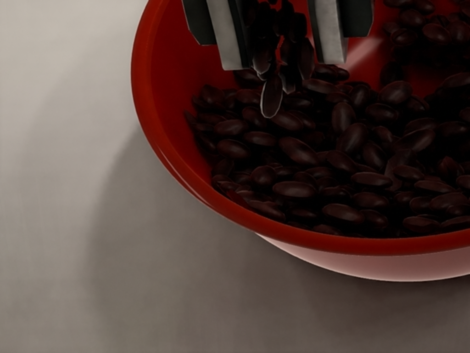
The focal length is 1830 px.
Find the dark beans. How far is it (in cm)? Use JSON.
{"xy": [281, 23], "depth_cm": 43.6}
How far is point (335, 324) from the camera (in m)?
0.539
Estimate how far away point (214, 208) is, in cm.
50.1
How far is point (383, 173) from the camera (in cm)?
54.2
